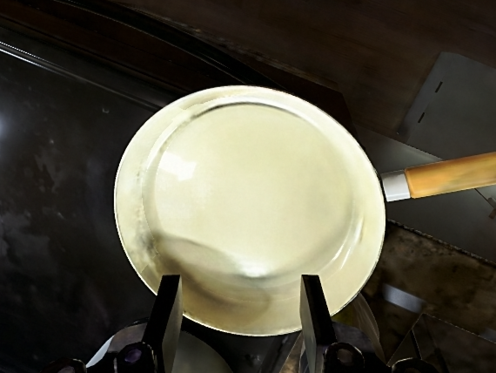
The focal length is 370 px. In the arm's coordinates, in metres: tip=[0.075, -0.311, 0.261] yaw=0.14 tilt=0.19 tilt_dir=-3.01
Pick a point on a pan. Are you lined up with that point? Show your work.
Pan: pixel (250, 240)
Going straight down, the gripper lands at: (287, 136)
Offset right in the image ≈ -0.041 m
Offset up in the image ≈ -0.132 m
Image right, in the arm's axes = (cos(yaw), sin(yaw)) = (cos(0.14), sin(0.14)) = (0.990, 0.140)
Image up, in the arm's axes = (-sin(yaw), cos(yaw)) = (-0.140, 0.990)
Move = offset right * image right + offset up * image up = -0.041 * (0.990, 0.140) + (-0.132) * (-0.140, 0.990) = (-0.022, -0.136) m
Goal = tip + move = (0.075, -0.311) + (-0.022, -0.136) = (0.053, -0.447) m
Distance to move = sqrt((-0.022)^2 + (-0.136)^2) = 0.138 m
Lined up (within 0.02 m)? 0.138 >= 0.02, so no
